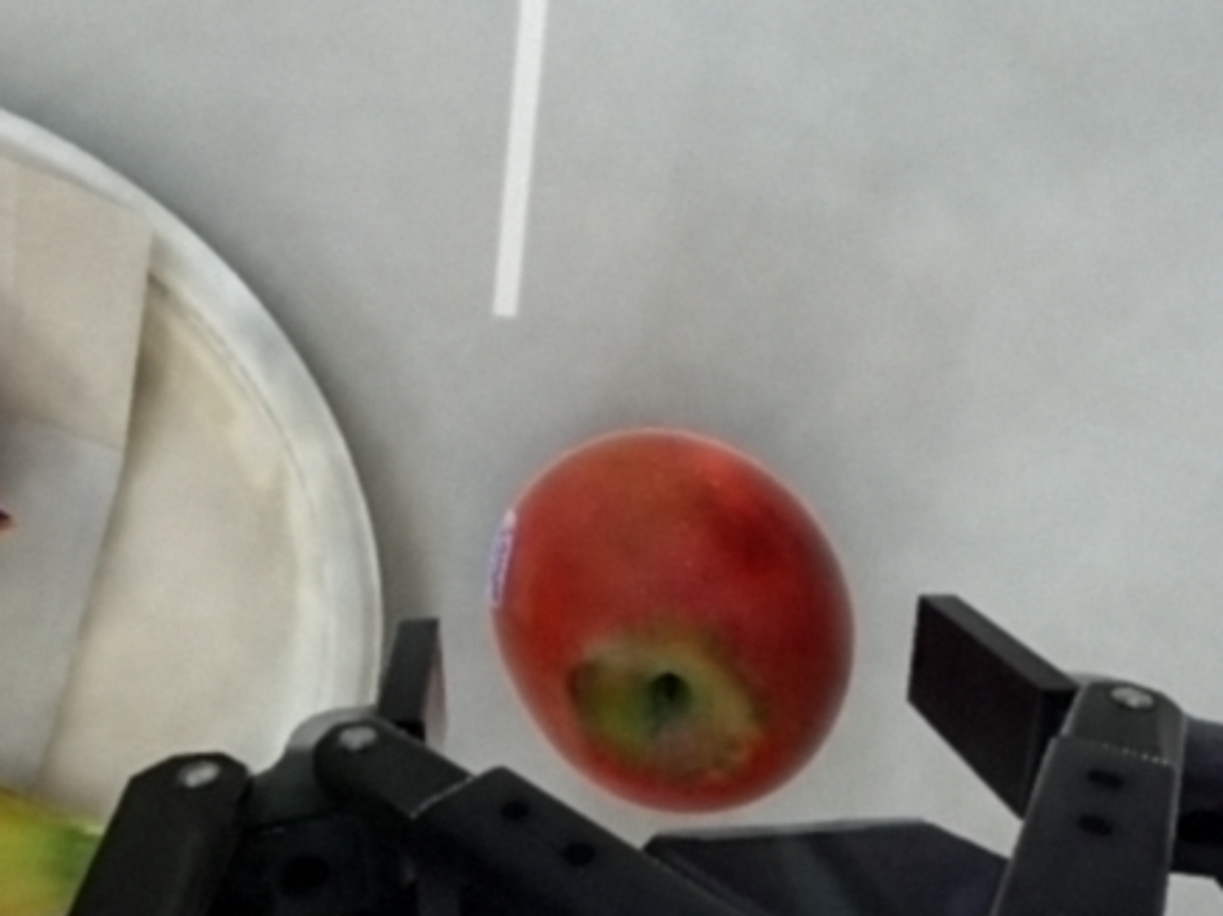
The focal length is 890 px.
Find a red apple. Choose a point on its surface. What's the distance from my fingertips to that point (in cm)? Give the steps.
Where the fingertips would meet: at (665, 624), depth ≈ 17.3 cm
Red apple: at (697, 607), depth ≈ 14.6 cm
Ahead = object depth - fingertip depth = 14.6 - 17.3 = -2.7 cm
Right of the fingertips ≈ 0.2 cm
Down from the fingertips ≈ -0.6 cm
Straight-line distance = √(ahead² + right² + down²) = √((-2.7)² + 0.2² + (-0.6)²) = 2.8 cm
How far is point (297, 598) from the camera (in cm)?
20.8
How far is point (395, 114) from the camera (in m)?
0.190
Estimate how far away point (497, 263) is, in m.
0.199
